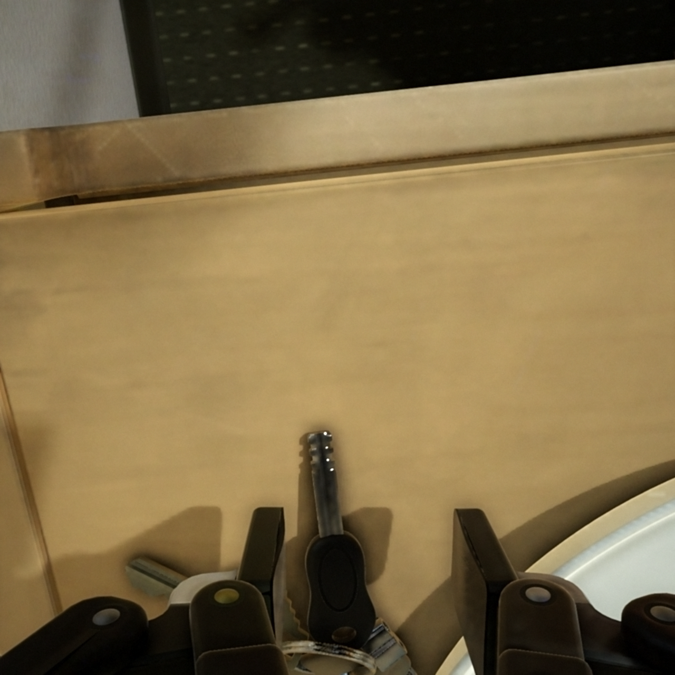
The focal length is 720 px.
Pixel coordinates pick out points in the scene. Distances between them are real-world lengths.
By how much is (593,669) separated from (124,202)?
0.467 feet

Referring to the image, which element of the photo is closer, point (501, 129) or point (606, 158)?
point (606, 158)

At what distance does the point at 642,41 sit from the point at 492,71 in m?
0.176

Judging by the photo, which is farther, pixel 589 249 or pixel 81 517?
pixel 81 517

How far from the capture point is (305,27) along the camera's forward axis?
83.3cm

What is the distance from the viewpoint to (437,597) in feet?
0.650

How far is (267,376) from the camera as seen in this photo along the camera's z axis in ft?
0.588

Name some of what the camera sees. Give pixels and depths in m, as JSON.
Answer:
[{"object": "keys", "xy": [350, 594], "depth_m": 0.183}]

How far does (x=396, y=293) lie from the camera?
173 millimetres

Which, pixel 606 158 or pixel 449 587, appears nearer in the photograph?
pixel 606 158

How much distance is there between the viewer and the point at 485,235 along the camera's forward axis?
0.553 feet

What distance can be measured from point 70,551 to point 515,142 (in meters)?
0.164

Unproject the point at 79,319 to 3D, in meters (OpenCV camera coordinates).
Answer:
(-0.063, -0.004, 0.175)

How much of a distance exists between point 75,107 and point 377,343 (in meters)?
0.490

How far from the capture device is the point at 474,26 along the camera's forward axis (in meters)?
0.834

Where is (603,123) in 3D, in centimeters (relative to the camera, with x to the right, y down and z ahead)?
(7.2, -5.8, 19.3)

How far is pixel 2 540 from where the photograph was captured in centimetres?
19.0

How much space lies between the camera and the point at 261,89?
2.801ft
